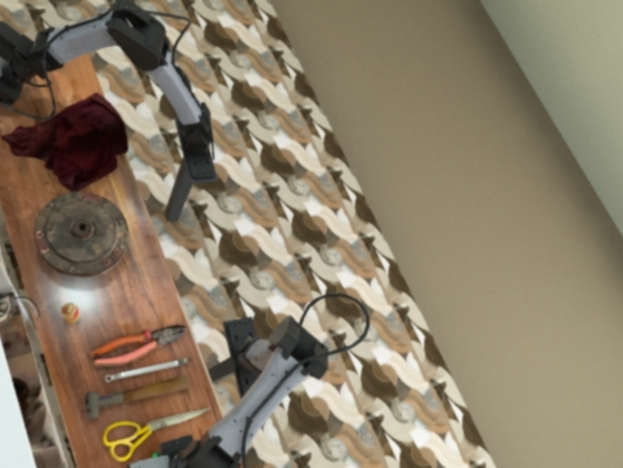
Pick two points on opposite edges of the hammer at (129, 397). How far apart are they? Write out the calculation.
True span ≈ 22.9 cm
Edges: (86, 406), (187, 387)
Span in pixels = √((187 - 86)² + (406 - 387)²) = 103 px
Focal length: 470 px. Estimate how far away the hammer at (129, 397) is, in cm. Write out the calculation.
Distance = focal length · true span / span in pixels = 470 · 22.9 / 103 = 104.5 cm
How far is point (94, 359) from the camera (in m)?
1.097
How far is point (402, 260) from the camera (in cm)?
207.1
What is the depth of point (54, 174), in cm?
121.6
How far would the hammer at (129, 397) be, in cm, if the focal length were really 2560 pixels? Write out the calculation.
Distance = focal length · true span / span in pixels = 2560 · 22.9 / 103 = 569.2 cm
